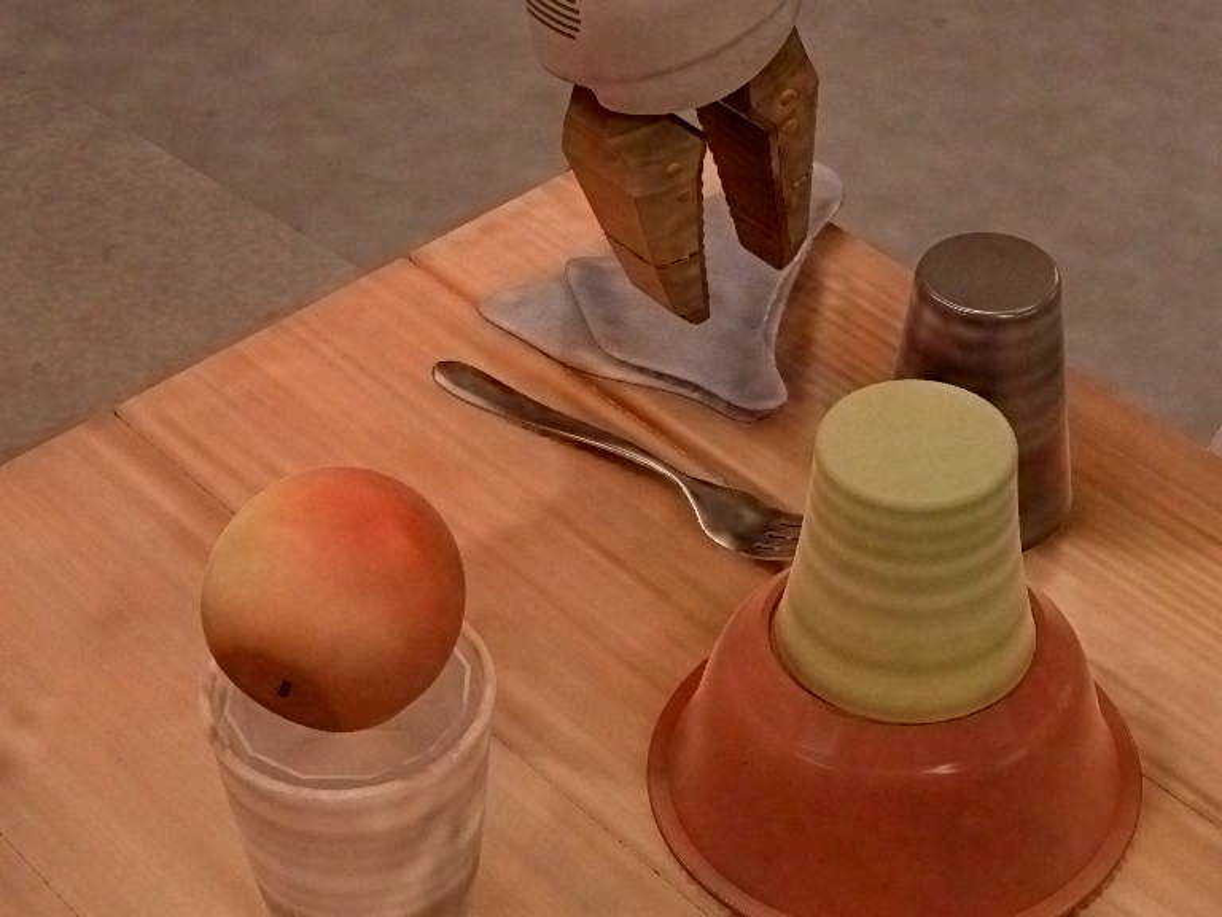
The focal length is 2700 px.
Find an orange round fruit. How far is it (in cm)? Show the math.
Pixel: (355, 642)
Opposite edges: (241, 691), (430, 503)
Span in the image = sqrt((430 - 241)^2 + (691 - 503)^2) = 267 px
True span ≈ 7.4 cm
Distance from the camera = focal length * true span / span in the image = 2700 * 7.4 / 267 = 74.8 cm
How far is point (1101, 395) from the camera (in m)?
1.053
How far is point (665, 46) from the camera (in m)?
0.878
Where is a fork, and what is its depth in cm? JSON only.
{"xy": [737, 532], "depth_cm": 99.3}
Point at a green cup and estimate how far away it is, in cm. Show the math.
Pixel: (872, 640)
Opposite edges: (905, 380), (905, 722)
Span in the image = 722 - 380 = 342 px
True span ≈ 10.4 cm
Distance from the camera = focal length * true span / span in the image = 2700 * 10.4 / 342 = 82.1 cm
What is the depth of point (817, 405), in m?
1.052
